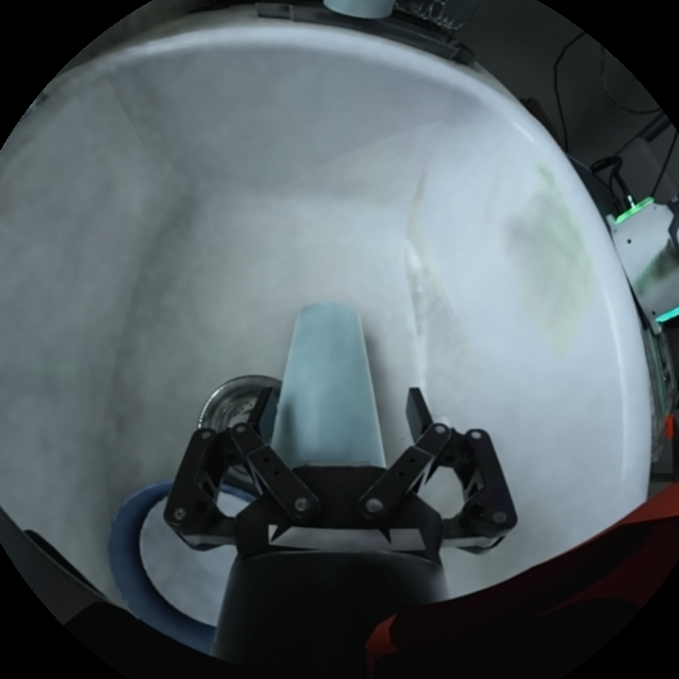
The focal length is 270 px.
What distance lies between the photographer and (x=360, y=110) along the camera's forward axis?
179mm

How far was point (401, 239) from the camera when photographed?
0.295m

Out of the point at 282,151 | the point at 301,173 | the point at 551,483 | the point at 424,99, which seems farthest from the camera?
the point at 301,173

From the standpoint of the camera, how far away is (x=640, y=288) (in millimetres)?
184

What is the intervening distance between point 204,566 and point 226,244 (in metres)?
0.323

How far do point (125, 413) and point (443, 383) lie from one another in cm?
30.2

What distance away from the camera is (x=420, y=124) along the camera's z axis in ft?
0.607

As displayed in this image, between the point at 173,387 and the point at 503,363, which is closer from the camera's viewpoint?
the point at 503,363

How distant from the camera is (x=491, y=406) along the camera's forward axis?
0.185 meters

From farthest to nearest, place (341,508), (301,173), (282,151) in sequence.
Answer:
(301,173) > (282,151) > (341,508)

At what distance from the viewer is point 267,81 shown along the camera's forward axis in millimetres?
150

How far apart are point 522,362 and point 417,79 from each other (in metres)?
0.239

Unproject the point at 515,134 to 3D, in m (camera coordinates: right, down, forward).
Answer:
(0.152, -0.181, 0.156)

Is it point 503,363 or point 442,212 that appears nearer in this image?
point 503,363

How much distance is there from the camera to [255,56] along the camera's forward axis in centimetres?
12.6

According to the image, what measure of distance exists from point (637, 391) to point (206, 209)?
401 mm

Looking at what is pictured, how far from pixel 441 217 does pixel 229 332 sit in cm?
24.4

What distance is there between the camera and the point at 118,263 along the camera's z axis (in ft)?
0.639

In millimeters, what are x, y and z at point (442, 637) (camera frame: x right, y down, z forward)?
(8, 24, 11)

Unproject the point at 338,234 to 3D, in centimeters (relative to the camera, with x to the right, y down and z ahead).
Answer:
(-0.1, -11.7, 29.1)

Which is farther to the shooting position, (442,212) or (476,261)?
(442,212)

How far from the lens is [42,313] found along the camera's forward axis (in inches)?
4.48

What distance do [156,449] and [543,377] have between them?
0.316 meters
